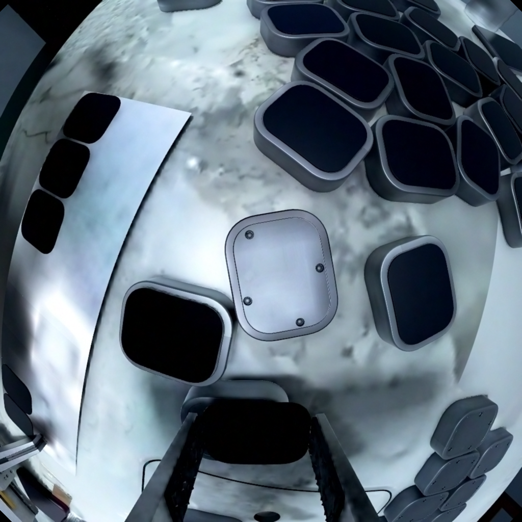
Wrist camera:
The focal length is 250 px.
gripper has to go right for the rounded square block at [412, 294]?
Yes.
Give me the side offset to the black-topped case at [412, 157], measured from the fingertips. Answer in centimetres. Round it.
Right by 9 centimetres.
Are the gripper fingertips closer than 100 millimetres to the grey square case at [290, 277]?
Yes.
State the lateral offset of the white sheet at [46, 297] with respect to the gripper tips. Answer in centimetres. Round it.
Left by 16 centimetres.
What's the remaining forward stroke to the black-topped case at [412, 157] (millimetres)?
13 millimetres.
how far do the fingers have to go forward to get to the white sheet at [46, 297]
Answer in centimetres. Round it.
3 centimetres.
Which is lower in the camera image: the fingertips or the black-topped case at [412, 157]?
The fingertips.
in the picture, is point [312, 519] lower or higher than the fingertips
Lower.
